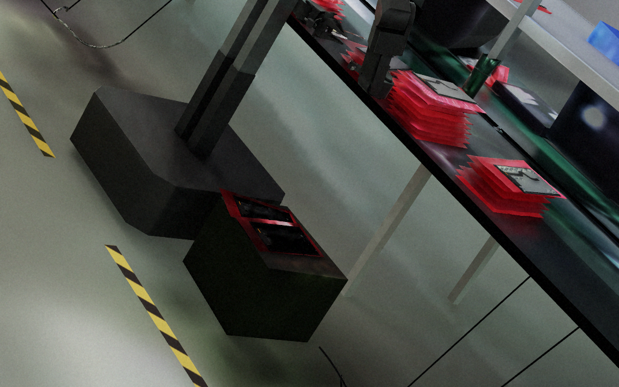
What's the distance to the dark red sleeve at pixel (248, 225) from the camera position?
3.94 m

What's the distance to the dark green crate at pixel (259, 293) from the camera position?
3.84 m

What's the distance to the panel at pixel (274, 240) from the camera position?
3.95 m

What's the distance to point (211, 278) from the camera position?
4.00 m

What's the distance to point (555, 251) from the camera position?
3.72 m

